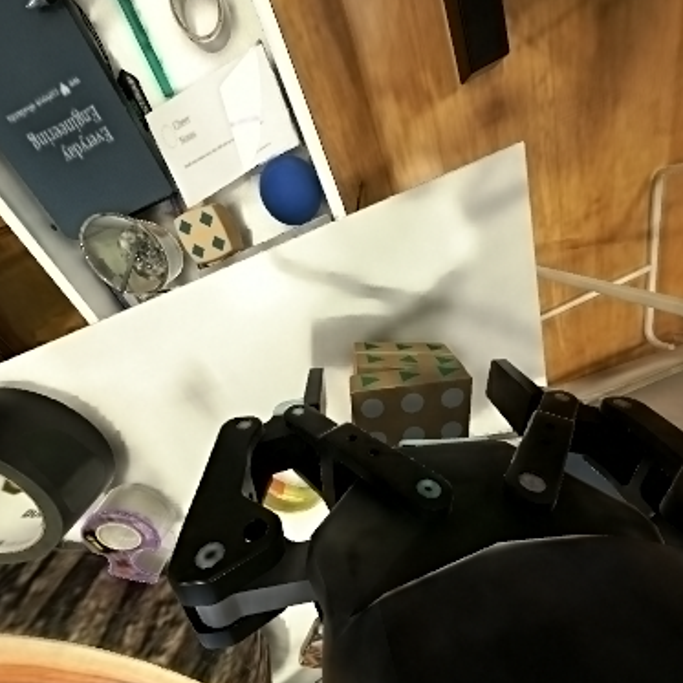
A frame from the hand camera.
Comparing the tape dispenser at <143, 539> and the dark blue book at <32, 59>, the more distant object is the dark blue book.
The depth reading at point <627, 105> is 79.6 centimetres.
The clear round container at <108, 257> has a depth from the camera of 38.5 centimetres.
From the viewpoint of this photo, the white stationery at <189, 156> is 36.3 centimetres away.
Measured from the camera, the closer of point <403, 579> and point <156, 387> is point <403, 579>.
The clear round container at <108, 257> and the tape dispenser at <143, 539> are 31.2 centimetres apart.
